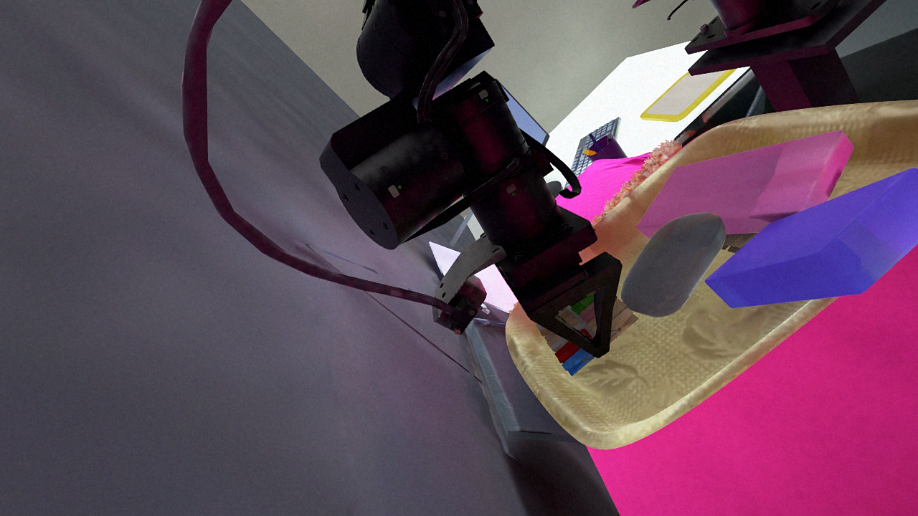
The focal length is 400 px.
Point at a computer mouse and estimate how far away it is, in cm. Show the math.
Position in the image: (681, 262)
Opposite edges: (639, 313), (706, 212)
Size in pixels = sqrt((706 - 639)**2 + (313 - 212)**2) = 121 px
Physical size ~ 8.8 cm
Distance from the camera = focal length * physical size / size in pixels = 400 * 8.8 / 121 = 29.1 cm
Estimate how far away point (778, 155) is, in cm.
29.7
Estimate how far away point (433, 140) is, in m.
0.232
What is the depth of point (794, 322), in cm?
20.3
